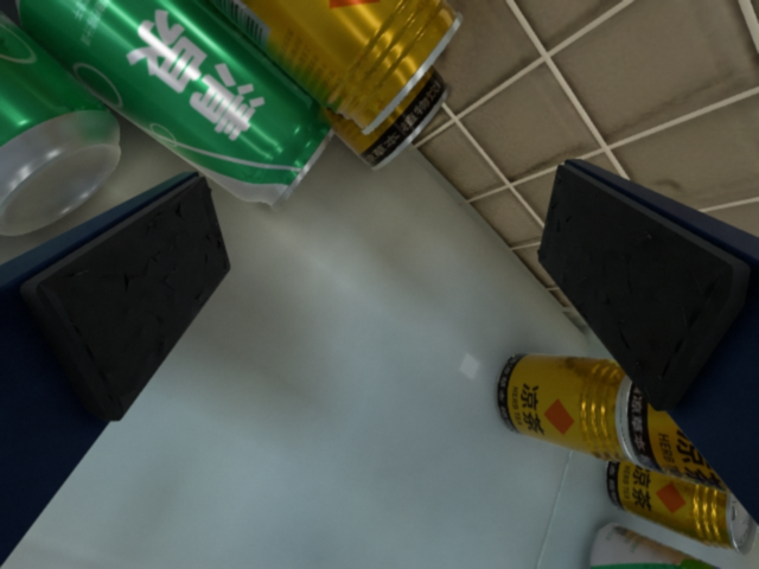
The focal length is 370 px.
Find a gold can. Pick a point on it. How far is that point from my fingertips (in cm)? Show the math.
Where the fingertips would meet: pixel (381, 219), depth ≈ 9.3 cm
Gold can: pixel (548, 383), depth ≈ 25.1 cm
Ahead = object depth - fingertip depth = 25.1 - 9.3 = 15.8 cm
Right of the fingertips ≈ 11.5 cm
Down from the fingertips ≈ 8.4 cm
Straight-line distance = √(ahead² + right² + down²) = √(15.8² + 11.5² + 8.4²) = 21.3 cm
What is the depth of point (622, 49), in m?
0.173
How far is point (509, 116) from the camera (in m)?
0.229
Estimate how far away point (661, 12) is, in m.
0.156
